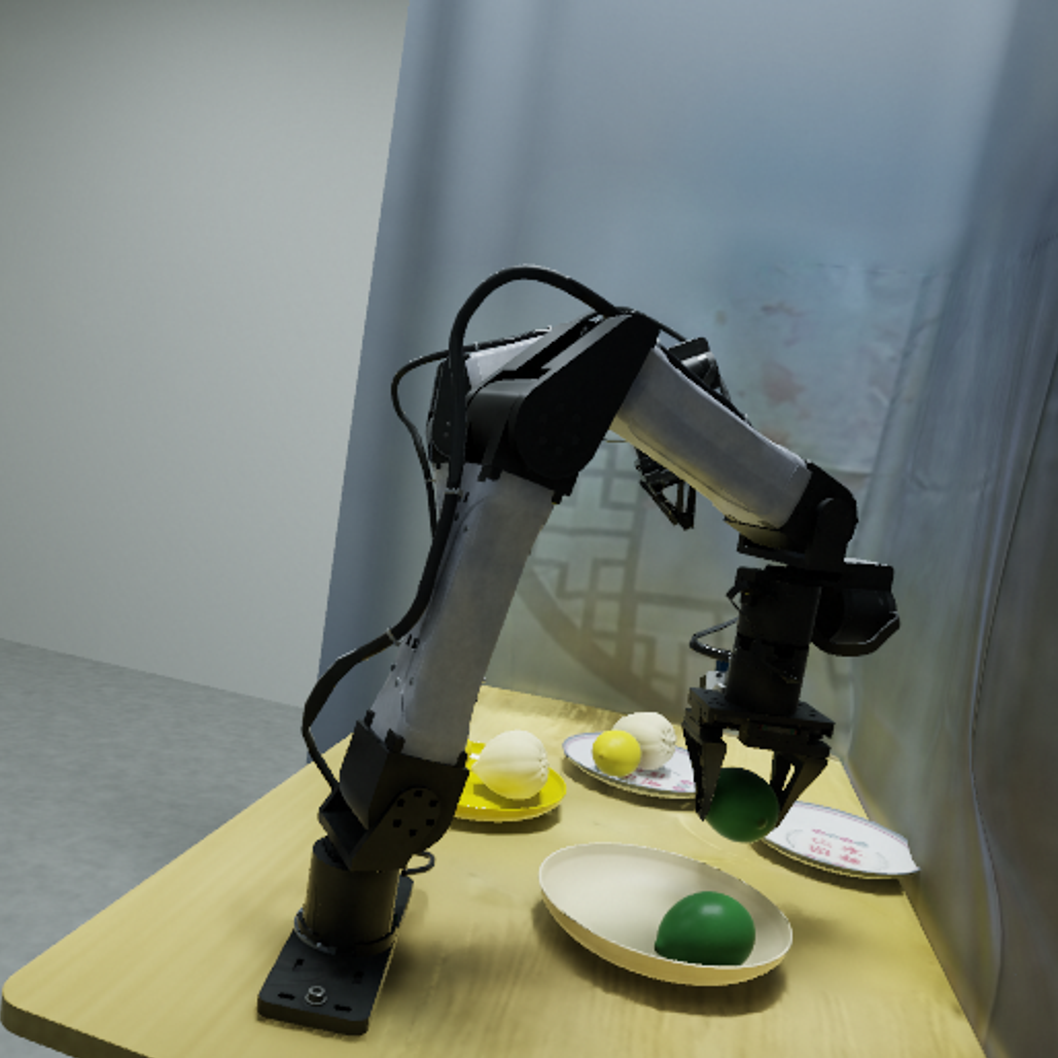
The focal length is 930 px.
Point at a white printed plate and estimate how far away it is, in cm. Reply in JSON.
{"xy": [834, 836], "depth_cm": 100.2}
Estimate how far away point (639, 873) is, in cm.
81.2
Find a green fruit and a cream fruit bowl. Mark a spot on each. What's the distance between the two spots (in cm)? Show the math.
Green fruit: pixel (731, 818), depth ≈ 74.4 cm
Cream fruit bowl: pixel (602, 890), depth ≈ 78.7 cm
Offset across the image ≈ 11.9 cm
Depth offset = 78.7 − 74.4 = 4.3 cm
Distance = √(offset across the image² + depth offset²) = √(11.9² + 4.3²) = 12.7 cm
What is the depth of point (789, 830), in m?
1.000
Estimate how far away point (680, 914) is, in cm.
66.3
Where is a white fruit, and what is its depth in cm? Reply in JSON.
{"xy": [507, 772], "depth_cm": 94.3}
